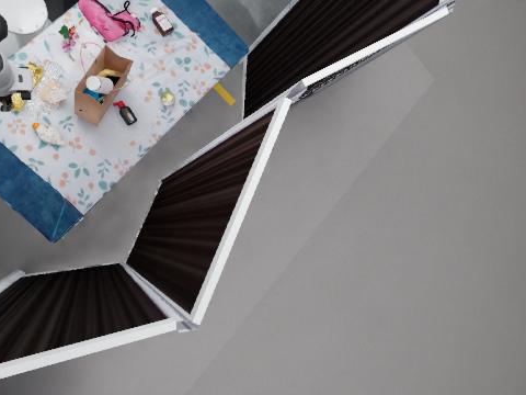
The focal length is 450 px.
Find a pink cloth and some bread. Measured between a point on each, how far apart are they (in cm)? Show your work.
Pink cloth: pixel (107, 27), depth ≈ 179.0 cm
Bread: pixel (53, 99), depth ≈ 170.2 cm
Offset across the image ≈ 35.4 cm
Depth offset = 179.0 - 170.2 = 8.8 cm
Distance = √(offset across the image² + depth offset²) = √(35.4² + 8.8²) = 36.5 cm
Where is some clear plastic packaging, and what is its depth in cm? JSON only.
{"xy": [50, 68], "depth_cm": 172.3}
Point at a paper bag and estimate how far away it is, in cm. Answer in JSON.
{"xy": [95, 113], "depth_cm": 168.0}
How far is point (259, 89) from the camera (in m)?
2.464
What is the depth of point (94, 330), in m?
0.909
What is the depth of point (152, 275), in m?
1.486
